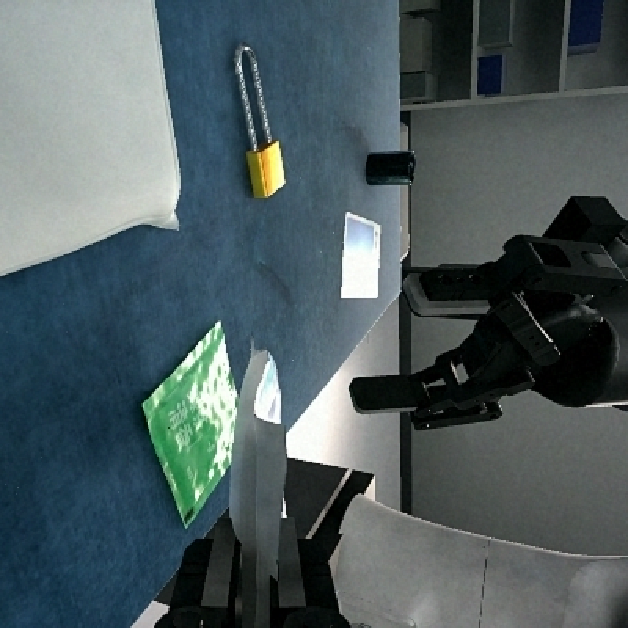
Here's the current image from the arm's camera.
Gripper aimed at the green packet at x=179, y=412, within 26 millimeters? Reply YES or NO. NO.
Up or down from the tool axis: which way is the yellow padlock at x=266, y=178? Up.
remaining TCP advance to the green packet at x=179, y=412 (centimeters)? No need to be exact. Around 20 centimeters.
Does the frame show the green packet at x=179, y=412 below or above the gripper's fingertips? Above.
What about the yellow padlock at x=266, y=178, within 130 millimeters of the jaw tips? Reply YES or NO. NO.
